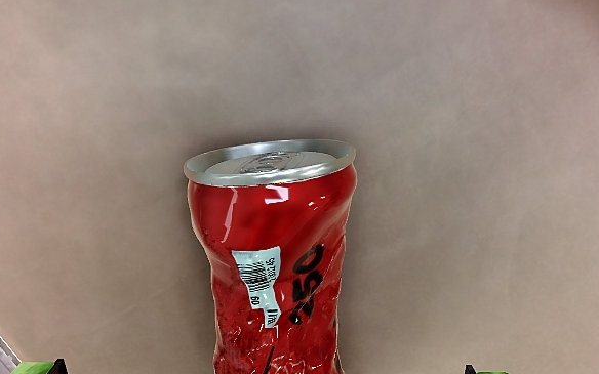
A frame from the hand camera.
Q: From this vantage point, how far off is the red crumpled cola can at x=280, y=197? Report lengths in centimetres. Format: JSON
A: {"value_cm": 8.7}
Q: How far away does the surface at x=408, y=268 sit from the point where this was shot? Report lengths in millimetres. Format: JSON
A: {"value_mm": 151}
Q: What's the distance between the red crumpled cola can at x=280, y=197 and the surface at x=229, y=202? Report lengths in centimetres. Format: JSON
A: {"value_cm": 1.3}
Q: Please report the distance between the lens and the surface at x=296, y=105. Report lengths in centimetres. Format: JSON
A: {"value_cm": 13.6}
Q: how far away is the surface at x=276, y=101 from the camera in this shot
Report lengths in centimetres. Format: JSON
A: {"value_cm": 13.5}
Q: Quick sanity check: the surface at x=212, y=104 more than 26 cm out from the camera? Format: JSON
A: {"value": false}
